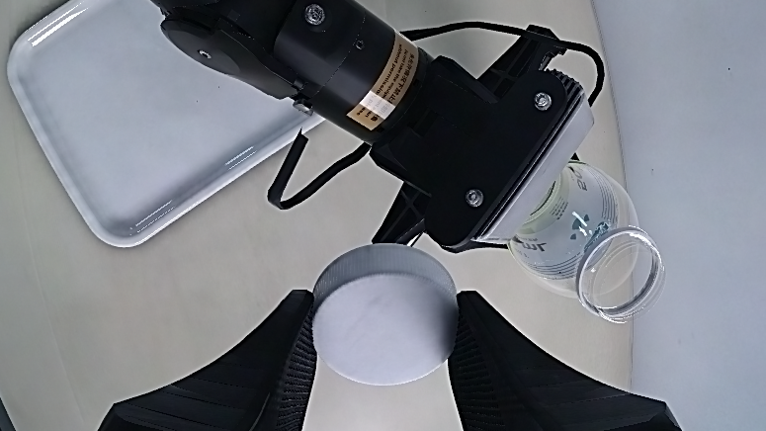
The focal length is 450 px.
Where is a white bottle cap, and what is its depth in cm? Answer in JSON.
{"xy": [398, 310], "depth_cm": 10.6}
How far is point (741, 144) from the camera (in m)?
0.328
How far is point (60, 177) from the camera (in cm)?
29.0
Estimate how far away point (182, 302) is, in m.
0.330
